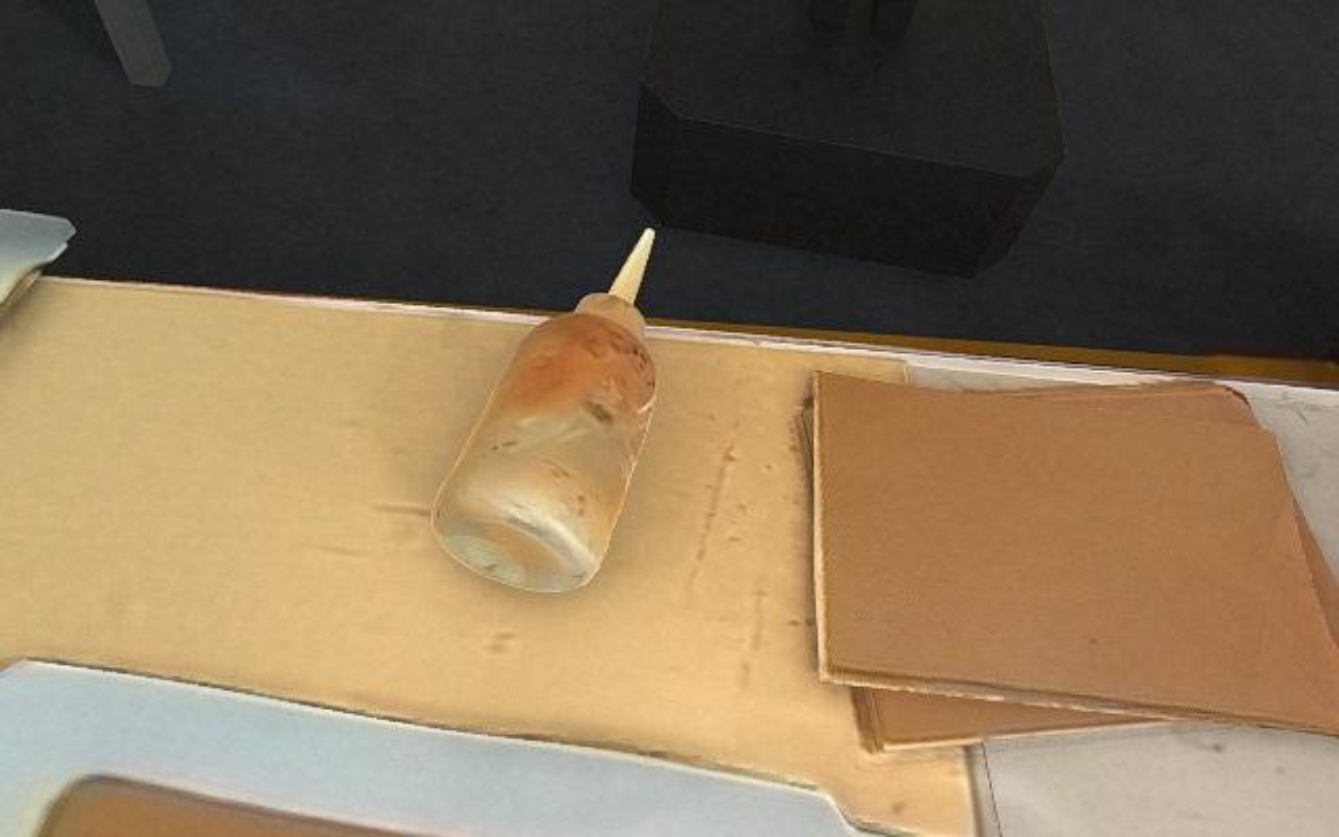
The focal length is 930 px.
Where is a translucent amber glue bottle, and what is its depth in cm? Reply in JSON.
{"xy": [498, 503], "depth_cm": 29.6}
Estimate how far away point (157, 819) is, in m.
0.287
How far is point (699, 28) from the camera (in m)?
1.363
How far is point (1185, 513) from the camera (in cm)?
38.8
